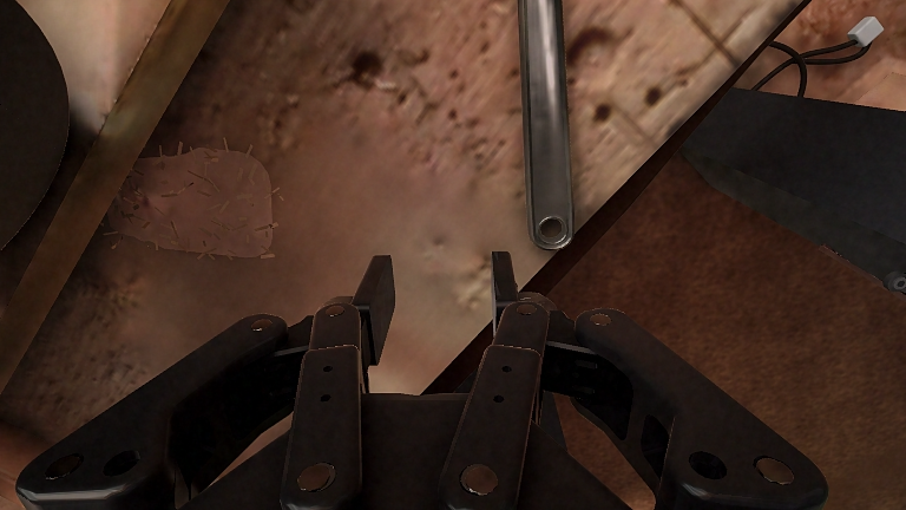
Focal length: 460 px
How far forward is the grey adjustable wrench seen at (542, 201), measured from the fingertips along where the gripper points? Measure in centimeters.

6.6 centimetres.

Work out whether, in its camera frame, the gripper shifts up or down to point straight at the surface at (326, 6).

Up.

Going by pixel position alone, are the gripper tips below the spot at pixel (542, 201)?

Yes.

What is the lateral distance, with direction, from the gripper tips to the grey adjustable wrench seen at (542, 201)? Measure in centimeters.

Right 4.5 centimetres.

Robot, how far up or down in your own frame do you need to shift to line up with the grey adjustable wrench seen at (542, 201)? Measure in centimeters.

Up 0.8 centimetres.

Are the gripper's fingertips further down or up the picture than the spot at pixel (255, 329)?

Up.

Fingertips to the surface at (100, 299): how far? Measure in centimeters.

21.4 centimetres.

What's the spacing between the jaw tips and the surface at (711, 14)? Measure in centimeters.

16.2 centimetres.

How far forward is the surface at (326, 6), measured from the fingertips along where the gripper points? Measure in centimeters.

7.2 centimetres.

